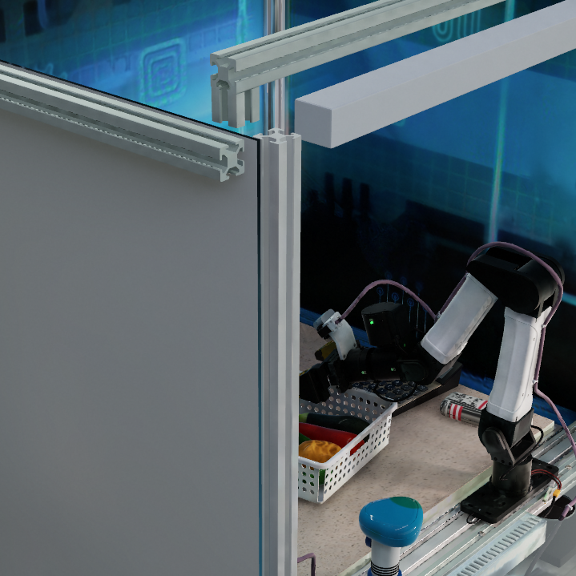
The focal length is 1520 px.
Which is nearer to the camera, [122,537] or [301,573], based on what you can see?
[122,537]

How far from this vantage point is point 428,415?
8.871 ft

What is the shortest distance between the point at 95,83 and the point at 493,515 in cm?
98.5

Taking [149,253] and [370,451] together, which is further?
[370,451]

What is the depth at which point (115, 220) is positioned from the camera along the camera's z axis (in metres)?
1.428

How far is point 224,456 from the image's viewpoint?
4.707 ft

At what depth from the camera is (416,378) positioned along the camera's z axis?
2.441m

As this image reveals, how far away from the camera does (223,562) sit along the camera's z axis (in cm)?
149.1

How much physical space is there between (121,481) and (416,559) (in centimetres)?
86.0

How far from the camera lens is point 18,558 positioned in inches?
68.70

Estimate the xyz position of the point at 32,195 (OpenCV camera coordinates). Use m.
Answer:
(-0.251, -0.090, 1.501)

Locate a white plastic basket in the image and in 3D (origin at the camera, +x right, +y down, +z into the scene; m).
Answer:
(332, 485), at (0.073, 0.320, 2.451)

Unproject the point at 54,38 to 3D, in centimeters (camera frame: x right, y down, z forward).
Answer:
(-38.0, -40.6, 250.4)

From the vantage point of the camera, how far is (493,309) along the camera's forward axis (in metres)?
2.795

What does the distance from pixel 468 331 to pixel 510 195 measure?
394 mm

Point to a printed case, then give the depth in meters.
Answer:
[454, 406], 2.678 meters

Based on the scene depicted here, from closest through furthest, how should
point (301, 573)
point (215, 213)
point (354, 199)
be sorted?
point (215, 213) < point (301, 573) < point (354, 199)

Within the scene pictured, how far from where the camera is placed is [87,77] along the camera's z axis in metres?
2.584

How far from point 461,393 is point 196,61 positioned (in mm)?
770
